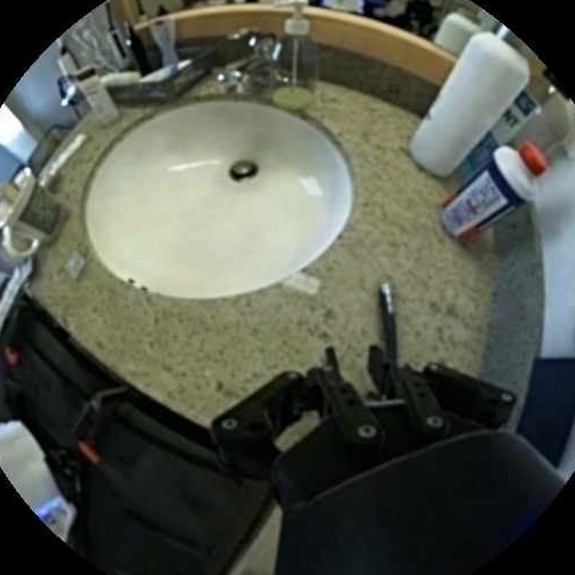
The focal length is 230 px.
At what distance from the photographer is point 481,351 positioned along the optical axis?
0.216 metres

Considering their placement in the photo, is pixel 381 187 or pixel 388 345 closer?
pixel 388 345

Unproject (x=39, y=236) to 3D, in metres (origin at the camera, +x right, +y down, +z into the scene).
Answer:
(-0.372, -0.076, 0.202)

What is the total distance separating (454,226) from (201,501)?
0.423m

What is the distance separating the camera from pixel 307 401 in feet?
0.362

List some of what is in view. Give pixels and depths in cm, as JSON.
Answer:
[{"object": "razor", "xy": [388, 325], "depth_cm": 20.7}, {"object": "grey tray", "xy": [160, 96], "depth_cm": 27.7}, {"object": "tall white bottle", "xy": [438, 141], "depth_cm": 21.8}, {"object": "black cylinder", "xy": [144, 67], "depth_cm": 28.1}, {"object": "mug", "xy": [46, 218], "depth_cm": 19.9}, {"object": "clear soap pump bottle", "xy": [299, 65], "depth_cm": 20.5}]

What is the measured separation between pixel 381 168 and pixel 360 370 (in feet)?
0.820

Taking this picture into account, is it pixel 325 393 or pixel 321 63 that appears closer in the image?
pixel 325 393

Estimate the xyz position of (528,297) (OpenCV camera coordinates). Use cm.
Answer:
(27.3, 1.1, 16.4)

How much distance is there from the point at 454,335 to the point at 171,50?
2.230ft

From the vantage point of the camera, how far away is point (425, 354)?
0.215 meters

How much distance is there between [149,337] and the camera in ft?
0.688

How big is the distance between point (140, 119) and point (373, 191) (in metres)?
0.423

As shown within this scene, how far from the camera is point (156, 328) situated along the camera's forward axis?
212mm

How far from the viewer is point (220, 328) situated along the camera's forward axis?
0.215 metres

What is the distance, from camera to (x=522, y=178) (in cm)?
12.2

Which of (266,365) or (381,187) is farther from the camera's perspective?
(381,187)

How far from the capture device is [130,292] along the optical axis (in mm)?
219
